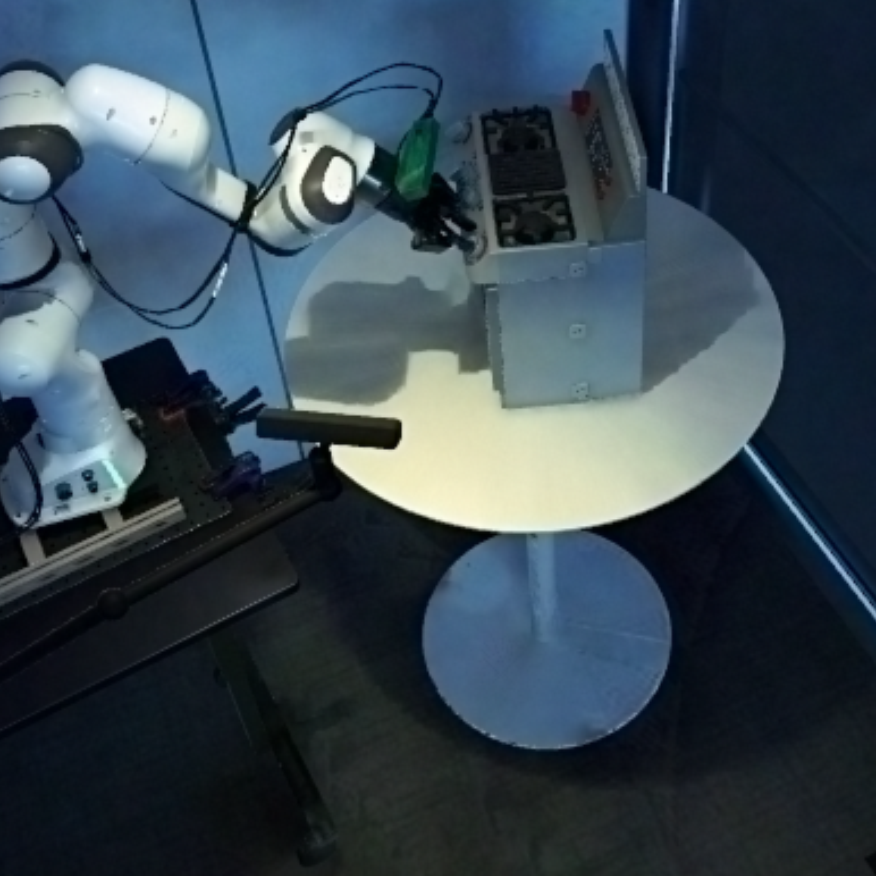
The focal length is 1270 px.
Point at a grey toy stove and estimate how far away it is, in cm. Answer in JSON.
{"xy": [550, 184], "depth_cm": 205.6}
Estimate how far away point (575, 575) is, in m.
3.15
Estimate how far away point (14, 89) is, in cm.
158.9
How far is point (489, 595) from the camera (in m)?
3.12
